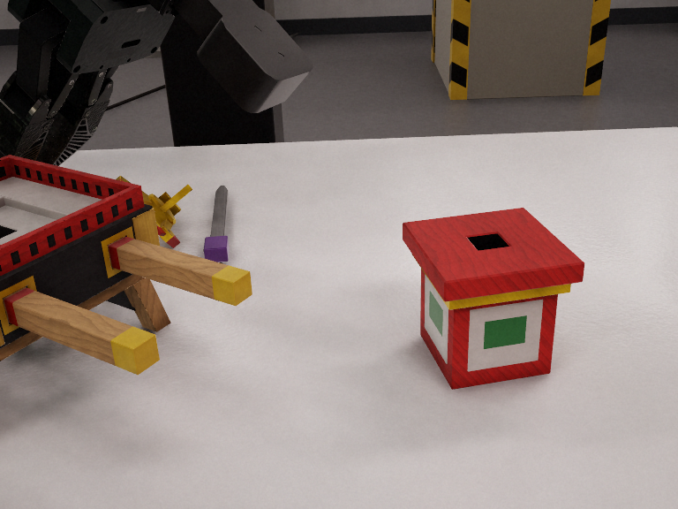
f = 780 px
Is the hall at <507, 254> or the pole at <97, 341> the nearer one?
The pole.
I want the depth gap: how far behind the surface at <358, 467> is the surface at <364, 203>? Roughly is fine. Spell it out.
Twenty-seven centimetres.
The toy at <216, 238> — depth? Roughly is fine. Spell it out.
Fifty-five centimetres.
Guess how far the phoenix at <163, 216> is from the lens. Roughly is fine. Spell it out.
Fifty-seven centimetres.
